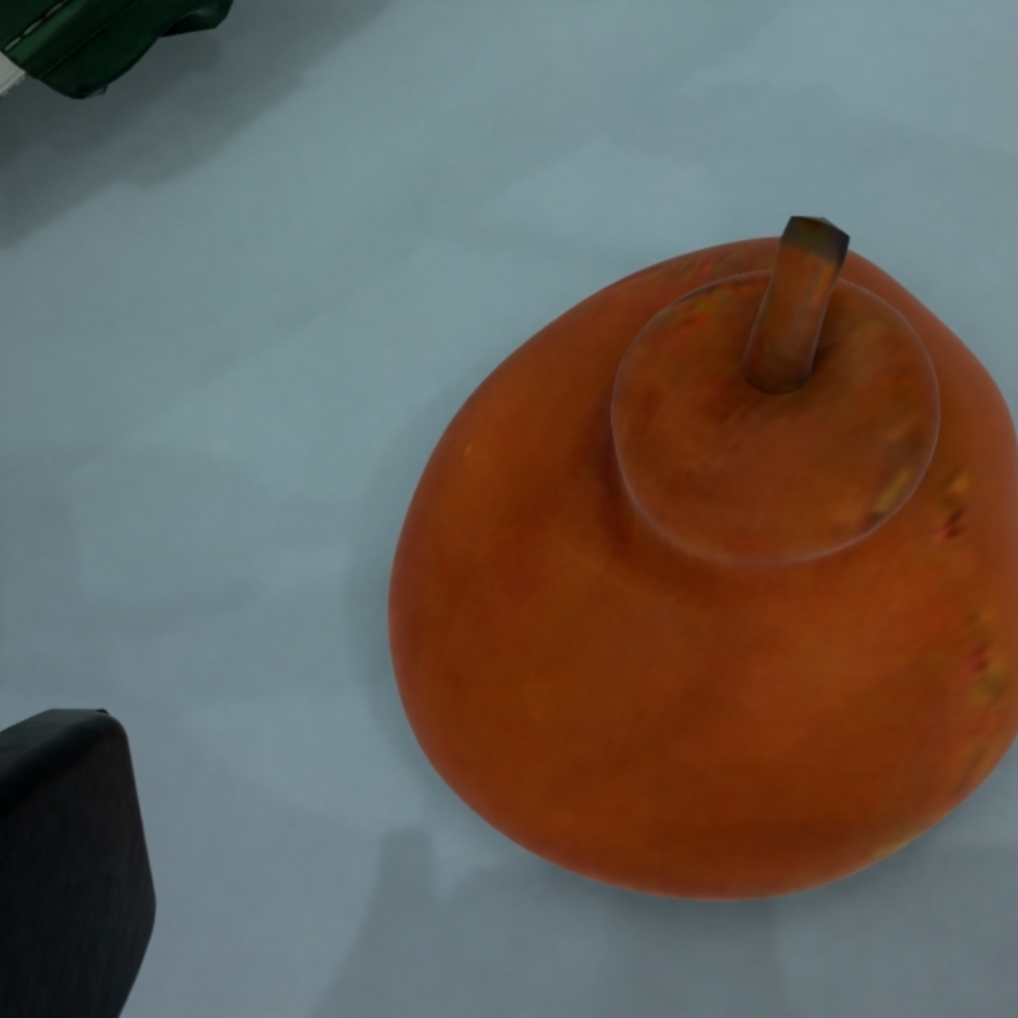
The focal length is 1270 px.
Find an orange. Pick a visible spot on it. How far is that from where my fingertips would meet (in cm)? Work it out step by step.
Where the fingertips would meet: at (685, 802), depth ≈ 10.4 cm
Orange: at (593, 614), depth ≈ 14.3 cm
Ahead = object depth - fingertip depth = 14.3 - 10.4 = 3.9 cm
Right of the fingertips ≈ -1.0 cm
Down from the fingertips ≈ -1.2 cm
Straight-line distance = √(ahead² + right² + down²) = √(3.9² + (-1.0)² + (-1.2)²) = 4.2 cm
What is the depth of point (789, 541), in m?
0.13
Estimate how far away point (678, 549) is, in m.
0.14
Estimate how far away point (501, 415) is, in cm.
16.0
